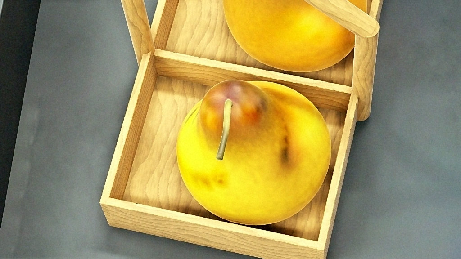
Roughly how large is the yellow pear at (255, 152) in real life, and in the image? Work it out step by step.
True span ≈ 7.8 cm
Edge pixels: (178, 133), (327, 171)
Span in the image = sqrt((327 - 178)^2 + (171 - 133)^2) = 154 px
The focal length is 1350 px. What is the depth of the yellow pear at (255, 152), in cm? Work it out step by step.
Depth = focal length * true span / span in the image = 1350 * 7.8 / 154 = 68.4 cm
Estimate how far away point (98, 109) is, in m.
0.74
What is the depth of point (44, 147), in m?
0.74
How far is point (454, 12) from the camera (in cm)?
75.7
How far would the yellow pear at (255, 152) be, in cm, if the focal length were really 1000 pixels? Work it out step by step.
Depth = focal length * true span / span in the image = 1000 * 7.8 / 154 = 50.6 cm
